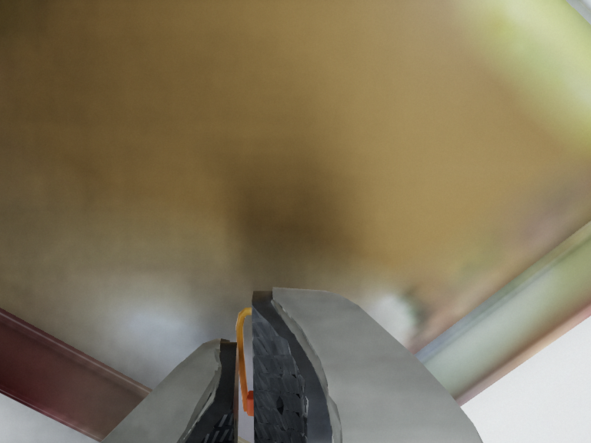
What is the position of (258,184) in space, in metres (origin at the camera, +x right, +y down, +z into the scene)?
(-0.006, -0.006, 0.140)

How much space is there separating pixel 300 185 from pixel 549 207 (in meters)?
0.043

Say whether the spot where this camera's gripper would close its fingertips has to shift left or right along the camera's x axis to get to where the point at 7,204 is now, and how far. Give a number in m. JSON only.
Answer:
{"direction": "left", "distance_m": 0.042}

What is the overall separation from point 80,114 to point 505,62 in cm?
6.7

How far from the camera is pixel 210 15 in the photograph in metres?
0.123

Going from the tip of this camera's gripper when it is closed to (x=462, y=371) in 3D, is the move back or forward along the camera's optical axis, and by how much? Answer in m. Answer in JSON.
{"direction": "forward", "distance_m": 0.022}

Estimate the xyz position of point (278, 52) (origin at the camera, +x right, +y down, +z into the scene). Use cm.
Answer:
(-0.3, -2.6, 12.6)

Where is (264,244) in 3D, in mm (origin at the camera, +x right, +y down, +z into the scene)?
(-6, 4, 148)

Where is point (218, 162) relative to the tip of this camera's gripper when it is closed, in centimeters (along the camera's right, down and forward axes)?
(-0.6, -3.0, 0.6)

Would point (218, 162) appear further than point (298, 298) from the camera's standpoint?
Yes

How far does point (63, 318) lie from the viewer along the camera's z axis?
158 millimetres

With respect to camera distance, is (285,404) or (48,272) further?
(48,272)

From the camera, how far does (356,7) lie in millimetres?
122

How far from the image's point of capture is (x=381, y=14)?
123 millimetres

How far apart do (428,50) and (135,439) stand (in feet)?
0.231

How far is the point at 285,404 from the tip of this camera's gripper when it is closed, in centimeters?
3.5

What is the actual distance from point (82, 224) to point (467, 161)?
0.067 meters

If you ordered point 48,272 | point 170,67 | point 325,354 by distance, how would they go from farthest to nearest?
point 48,272 > point 170,67 > point 325,354

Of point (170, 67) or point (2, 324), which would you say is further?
point (2, 324)

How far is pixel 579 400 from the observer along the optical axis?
17.6cm

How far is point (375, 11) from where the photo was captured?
0.403 feet

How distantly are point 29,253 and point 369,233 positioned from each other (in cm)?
6.1

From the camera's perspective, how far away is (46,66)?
127 mm

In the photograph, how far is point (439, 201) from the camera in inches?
5.62

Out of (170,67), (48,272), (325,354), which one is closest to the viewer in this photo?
(325,354)

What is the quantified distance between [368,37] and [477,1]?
0.054 feet

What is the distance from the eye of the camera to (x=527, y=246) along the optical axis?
5.86 inches
